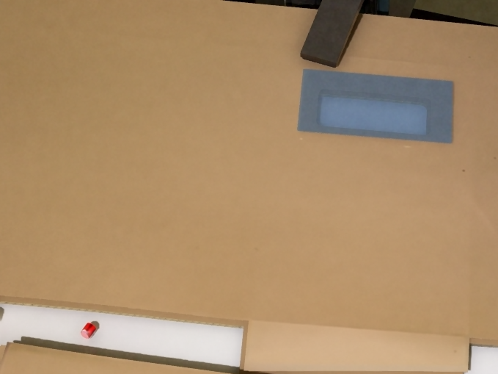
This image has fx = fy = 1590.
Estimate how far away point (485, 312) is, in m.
0.91
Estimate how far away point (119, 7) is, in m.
1.03
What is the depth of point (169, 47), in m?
1.01
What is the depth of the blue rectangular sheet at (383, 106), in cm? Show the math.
Real size: about 9.5 cm
Edge pixels: (300, 99), (452, 112)
Size in pixels = sqrt((452 - 300)^2 + (112 - 99)^2) = 153 px
Distance from the camera = focal length * real size / size in pixels = 1590 * 9.5 / 153 = 98.7 cm
